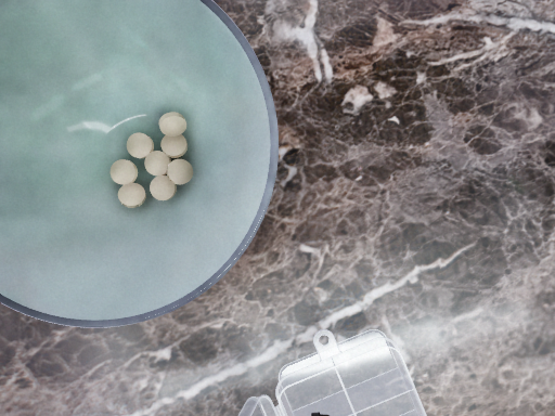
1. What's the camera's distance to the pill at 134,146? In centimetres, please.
15.3 cm
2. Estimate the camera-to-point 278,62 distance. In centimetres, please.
16.8 cm
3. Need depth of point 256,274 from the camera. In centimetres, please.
17.2 cm
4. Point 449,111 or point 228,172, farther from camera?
Point 449,111
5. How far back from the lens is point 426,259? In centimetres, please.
17.4 cm
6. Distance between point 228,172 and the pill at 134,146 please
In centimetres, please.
4.8 cm
